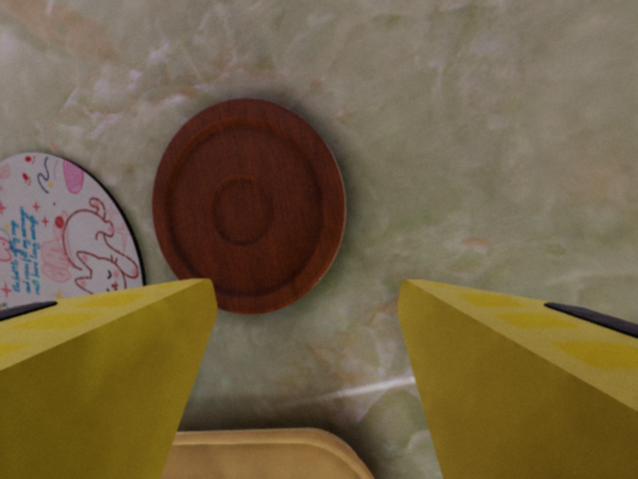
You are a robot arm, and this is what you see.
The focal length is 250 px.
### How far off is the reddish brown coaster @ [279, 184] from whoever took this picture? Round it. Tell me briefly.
Measured from the camera, the reddish brown coaster @ [279, 184] is 12 centimeters away.

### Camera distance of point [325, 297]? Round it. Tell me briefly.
From the lens, point [325, 297] is about 13 centimeters away.

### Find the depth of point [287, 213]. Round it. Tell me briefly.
Seen from the camera, point [287, 213] lies at a depth of 12 centimeters.

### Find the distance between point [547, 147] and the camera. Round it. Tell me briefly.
Point [547, 147] sits 10 centimeters from the camera.

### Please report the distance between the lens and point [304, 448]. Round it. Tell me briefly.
The camera sees point [304, 448] at a depth of 14 centimeters.

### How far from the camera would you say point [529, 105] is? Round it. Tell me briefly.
Seen from the camera, point [529, 105] lies at a depth of 10 centimeters.

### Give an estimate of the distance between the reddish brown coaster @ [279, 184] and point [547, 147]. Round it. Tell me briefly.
The actual distance between the reddish brown coaster @ [279, 184] and point [547, 147] is close to 12 centimeters.

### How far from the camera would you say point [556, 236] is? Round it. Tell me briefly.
The camera sees point [556, 236] at a depth of 10 centimeters.

